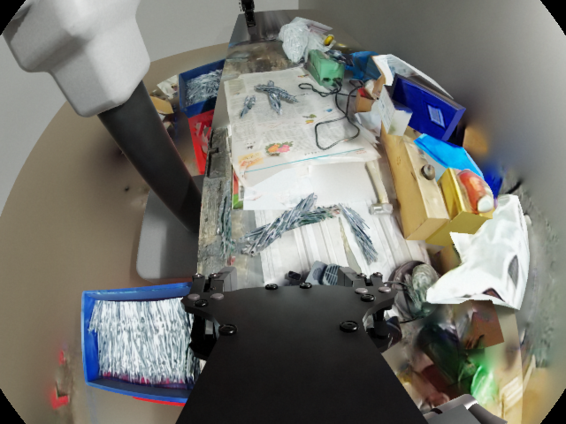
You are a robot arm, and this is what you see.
Quick one: fingertip distance to the tan box at (425, 199)?
a. 56 centimeters
b. 33 centimeters
c. 20 centimeters
d. 95 centimeters
-> b
How far do the fingertips need to slide left or right to match up with the white plastic bag at (489, 250)?
a. 35 centimeters to the left
b. 35 centimeters to the right
-> b
Does the spot at (462, 230) lie on the left-hand or right-hand side of the gripper?
a. right
b. left
-> a
Left or right of the gripper: the spot at (98, 41)?
a. left
b. right
-> a
